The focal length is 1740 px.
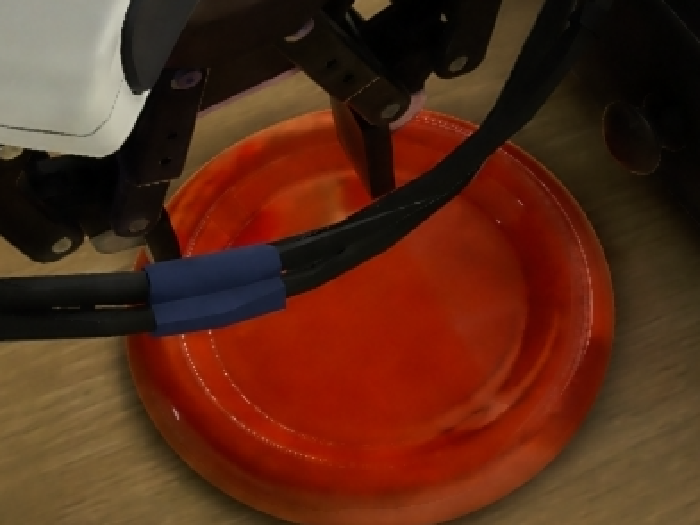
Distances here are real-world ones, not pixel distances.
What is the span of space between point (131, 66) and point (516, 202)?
11.84 inches

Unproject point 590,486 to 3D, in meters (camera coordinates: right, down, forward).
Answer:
(0.068, 0.063, 0.501)

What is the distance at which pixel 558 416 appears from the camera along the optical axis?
501 millimetres

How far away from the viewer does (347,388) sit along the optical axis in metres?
0.511

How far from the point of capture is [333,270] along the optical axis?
1.012ft

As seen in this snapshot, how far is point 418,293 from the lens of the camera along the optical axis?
527mm

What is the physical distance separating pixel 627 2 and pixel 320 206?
0.111 m

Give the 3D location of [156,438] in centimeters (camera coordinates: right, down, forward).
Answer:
(-5.6, 5.1, 50.6)

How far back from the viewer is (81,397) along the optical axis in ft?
1.678

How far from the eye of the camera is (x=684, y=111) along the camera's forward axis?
1.676 ft

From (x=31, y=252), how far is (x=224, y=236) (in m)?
0.143

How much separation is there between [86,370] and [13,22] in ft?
0.935

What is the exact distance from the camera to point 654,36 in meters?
0.507

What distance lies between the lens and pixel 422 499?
488 mm

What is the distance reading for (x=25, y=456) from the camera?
1.647 ft

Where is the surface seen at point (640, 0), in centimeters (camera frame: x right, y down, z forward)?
(8.3, -7.5, 50.7)
